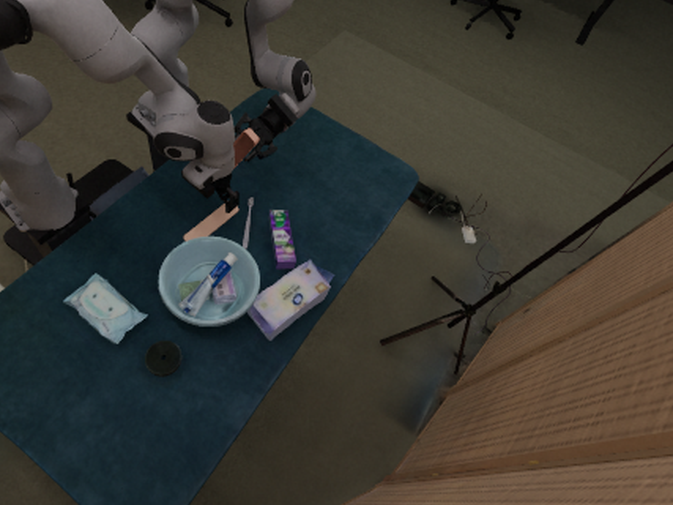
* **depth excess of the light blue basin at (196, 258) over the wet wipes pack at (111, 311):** 167 millimeters
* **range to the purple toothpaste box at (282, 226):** 1234 millimeters
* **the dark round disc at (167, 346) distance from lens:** 985 millimeters
